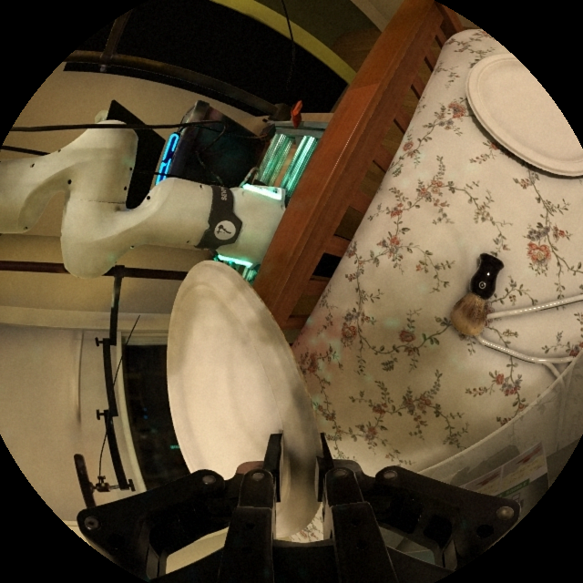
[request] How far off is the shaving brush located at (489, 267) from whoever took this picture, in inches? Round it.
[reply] Maybe 8 inches.
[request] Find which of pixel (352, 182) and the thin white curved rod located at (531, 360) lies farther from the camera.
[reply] I think pixel (352, 182).
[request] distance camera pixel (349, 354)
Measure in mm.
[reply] Estimated at 372 millimeters.
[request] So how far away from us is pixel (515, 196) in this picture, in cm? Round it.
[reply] 17 centimeters, roughly.
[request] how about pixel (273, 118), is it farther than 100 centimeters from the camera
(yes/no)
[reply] No.
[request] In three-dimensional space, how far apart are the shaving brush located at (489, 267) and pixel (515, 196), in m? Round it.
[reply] Close to 0.12 meters.
